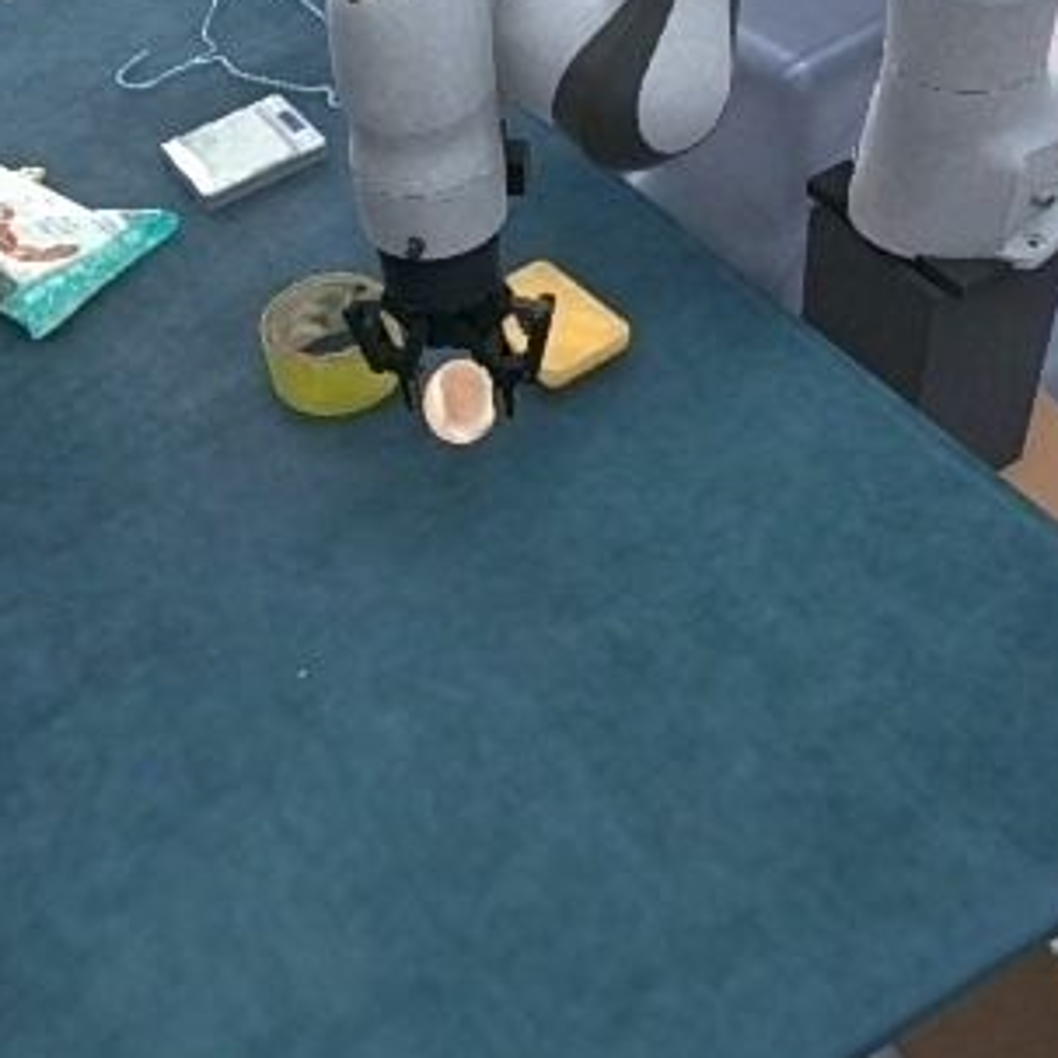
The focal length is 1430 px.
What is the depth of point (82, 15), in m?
1.566
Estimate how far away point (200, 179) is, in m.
1.275
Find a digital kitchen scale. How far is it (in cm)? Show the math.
Position in the image: (246, 148)
Opposite edges: (181, 180), (306, 122)
Apparent size = sqrt((306 - 181)^2 + (180 - 122)^2) = 138 px
Physical size: about 12.9 cm
Distance = focal length * physical size / apparent size = 1430 * 12.9 / 138 = 133.7 cm
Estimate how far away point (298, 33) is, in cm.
147.1
